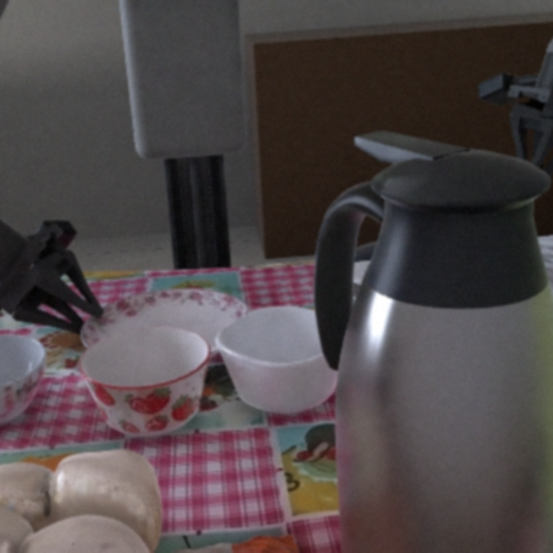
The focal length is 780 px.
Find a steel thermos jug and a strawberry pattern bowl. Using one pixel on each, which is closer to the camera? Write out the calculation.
Steel thermos jug: at (414, 474), depth ≈ 39.9 cm
Strawberry pattern bowl: at (141, 373), depth ≈ 73.5 cm
Comparison: 39.9 < 73.5
Answer: steel thermos jug
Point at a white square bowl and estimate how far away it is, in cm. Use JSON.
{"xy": [272, 340], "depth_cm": 75.6}
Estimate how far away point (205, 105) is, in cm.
115.6
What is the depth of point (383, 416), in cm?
40.1
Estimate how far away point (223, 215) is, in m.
1.35
